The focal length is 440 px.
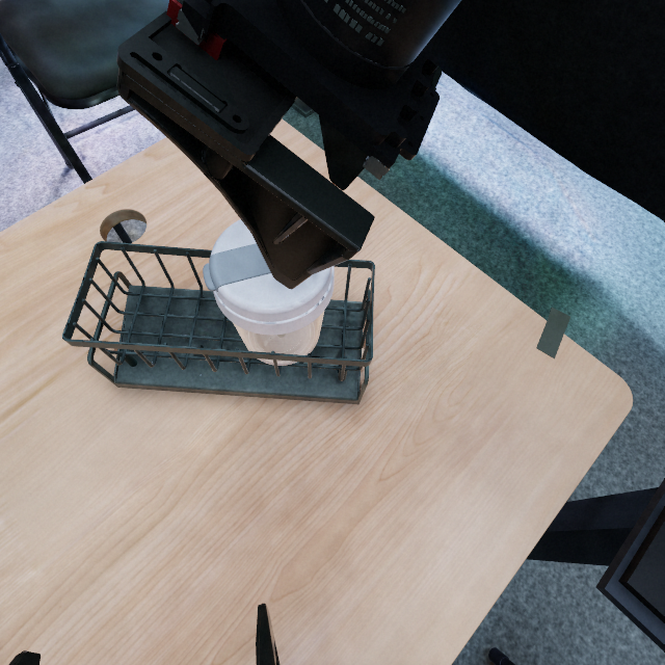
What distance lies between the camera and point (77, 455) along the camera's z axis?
38.1 centimetres

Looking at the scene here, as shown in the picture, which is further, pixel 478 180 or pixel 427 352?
pixel 478 180

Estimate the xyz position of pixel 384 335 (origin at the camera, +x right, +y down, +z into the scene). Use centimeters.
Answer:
(5.3, 0.3, 44.3)

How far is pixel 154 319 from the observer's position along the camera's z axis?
405 millimetres

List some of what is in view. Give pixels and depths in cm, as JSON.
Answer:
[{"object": "dark green wire basket", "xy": [180, 342], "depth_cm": 40.3}]

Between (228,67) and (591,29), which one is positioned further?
(591,29)

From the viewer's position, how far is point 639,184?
3.533 feet

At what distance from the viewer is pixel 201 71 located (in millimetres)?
151

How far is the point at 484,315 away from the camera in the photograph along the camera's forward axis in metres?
0.46

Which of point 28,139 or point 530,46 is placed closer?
point 530,46

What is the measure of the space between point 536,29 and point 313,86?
3.909 feet

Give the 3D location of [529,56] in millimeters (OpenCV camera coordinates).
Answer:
(491, -688, 1084)

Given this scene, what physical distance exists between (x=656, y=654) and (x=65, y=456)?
3.620ft

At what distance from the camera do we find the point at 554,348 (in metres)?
0.44

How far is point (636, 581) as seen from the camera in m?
0.33

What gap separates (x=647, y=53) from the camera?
2.980 ft

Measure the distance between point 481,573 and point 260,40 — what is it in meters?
0.39

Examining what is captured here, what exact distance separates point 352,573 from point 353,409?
134 millimetres
